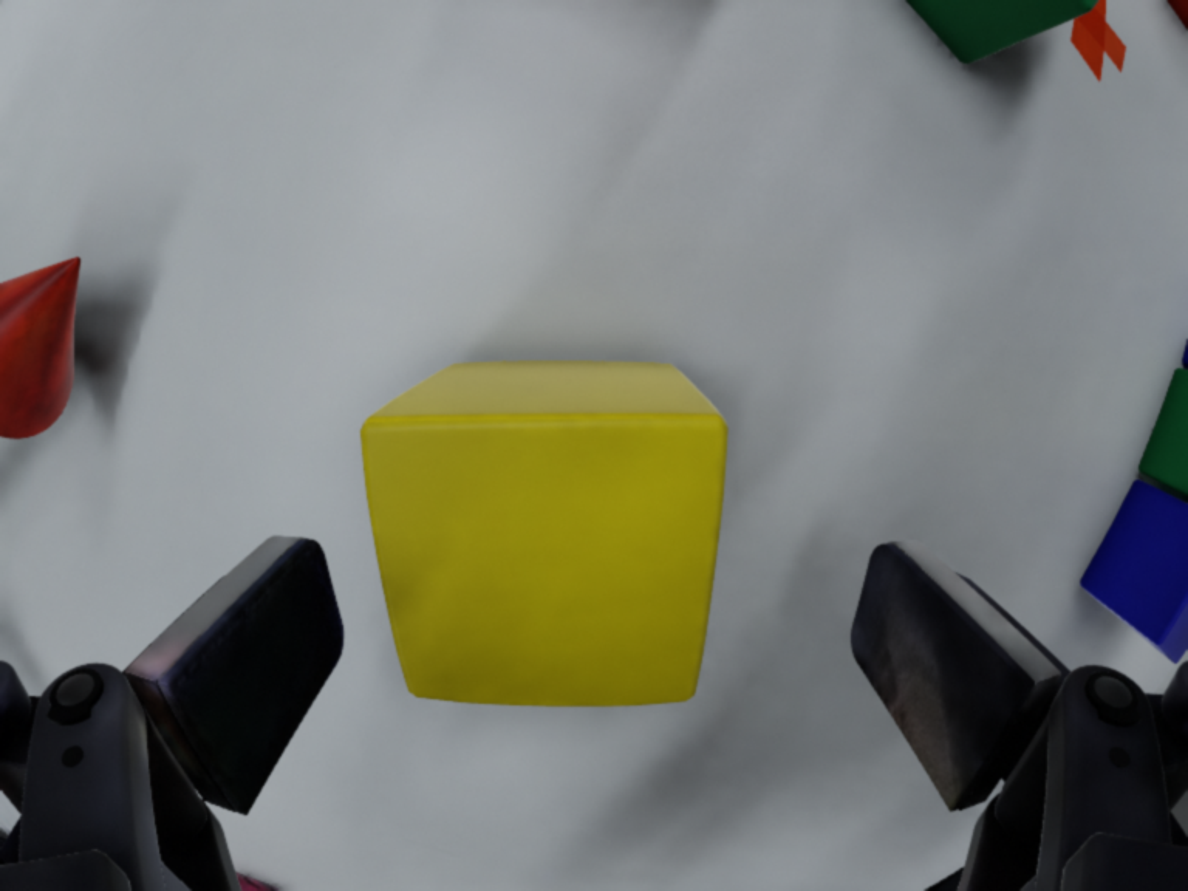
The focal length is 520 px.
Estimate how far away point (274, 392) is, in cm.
11.1
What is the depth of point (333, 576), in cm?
12.6
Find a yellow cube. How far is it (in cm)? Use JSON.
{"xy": [525, 512], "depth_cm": 6.7}
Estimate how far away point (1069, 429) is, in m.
0.120
